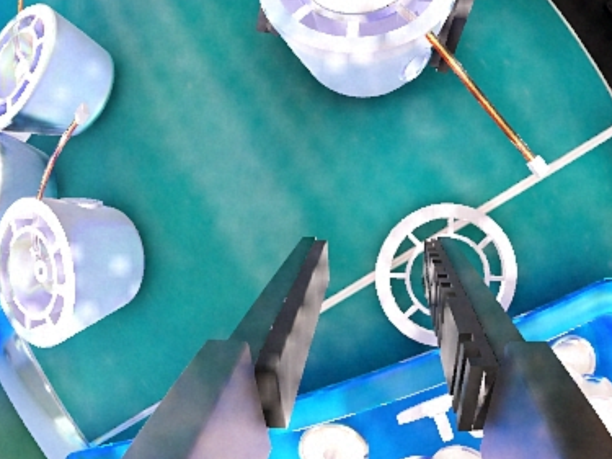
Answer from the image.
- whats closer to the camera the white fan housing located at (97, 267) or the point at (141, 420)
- The white fan housing located at (97, 267) is nearer.
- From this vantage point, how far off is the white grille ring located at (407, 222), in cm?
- Its depth is about 14.2 cm.
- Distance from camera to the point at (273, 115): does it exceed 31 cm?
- nope
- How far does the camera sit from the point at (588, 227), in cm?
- It's 13.0 cm away.
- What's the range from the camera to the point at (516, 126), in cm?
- Its depth is about 13.5 cm.
